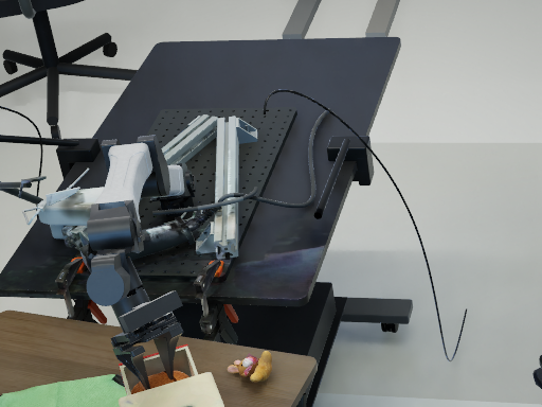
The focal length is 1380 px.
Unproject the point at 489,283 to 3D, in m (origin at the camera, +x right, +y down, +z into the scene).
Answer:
(0.565, 0.207, 3.556)

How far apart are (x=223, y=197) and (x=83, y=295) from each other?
312 mm

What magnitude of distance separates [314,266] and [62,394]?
496mm

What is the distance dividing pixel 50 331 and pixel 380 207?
164.5 cm

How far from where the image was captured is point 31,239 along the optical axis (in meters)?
2.660

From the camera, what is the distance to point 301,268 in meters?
2.444

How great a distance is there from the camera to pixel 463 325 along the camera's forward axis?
134.65 inches

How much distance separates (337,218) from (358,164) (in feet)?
0.615

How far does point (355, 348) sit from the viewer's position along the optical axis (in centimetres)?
341.2

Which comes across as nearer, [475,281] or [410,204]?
[475,281]

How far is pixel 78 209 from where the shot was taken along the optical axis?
100.28 inches

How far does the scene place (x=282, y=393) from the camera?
2.217 metres

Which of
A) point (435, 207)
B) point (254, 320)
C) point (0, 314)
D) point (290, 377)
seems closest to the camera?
point (290, 377)

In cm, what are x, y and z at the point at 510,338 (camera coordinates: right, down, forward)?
(58.6, 33.0, 336.1)

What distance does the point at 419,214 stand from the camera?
152.11 inches

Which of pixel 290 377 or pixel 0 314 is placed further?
pixel 0 314

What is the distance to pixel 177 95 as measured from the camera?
3078 millimetres
